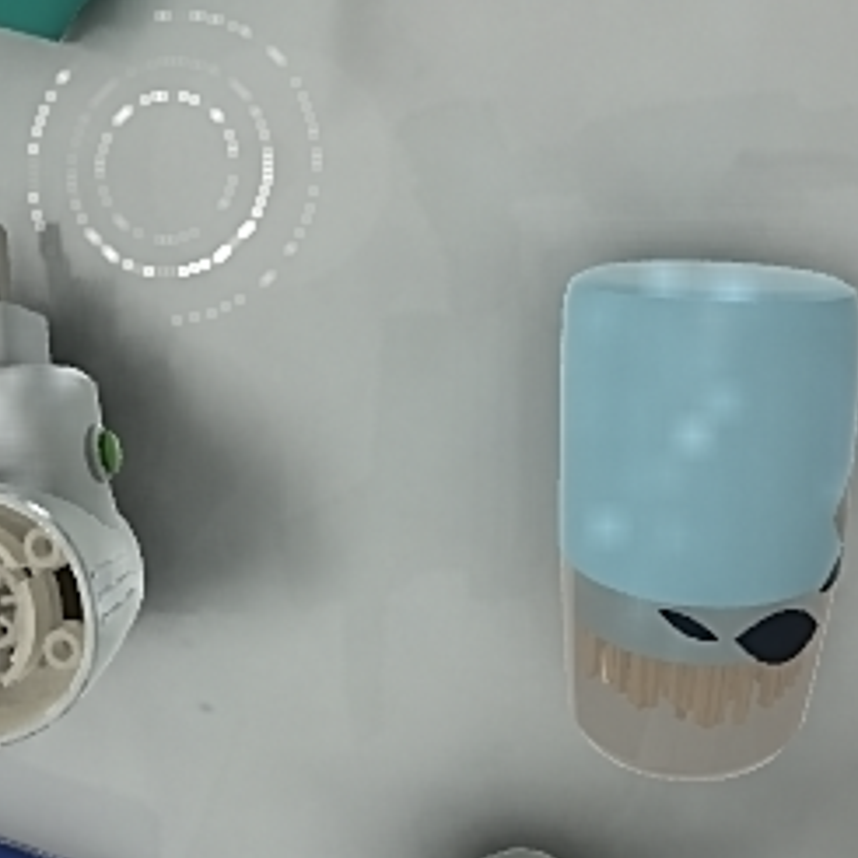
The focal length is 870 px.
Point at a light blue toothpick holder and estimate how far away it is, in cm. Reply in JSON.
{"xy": [712, 386], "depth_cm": 10.5}
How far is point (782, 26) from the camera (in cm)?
13.1
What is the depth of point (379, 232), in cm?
14.0
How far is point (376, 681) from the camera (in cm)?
16.6
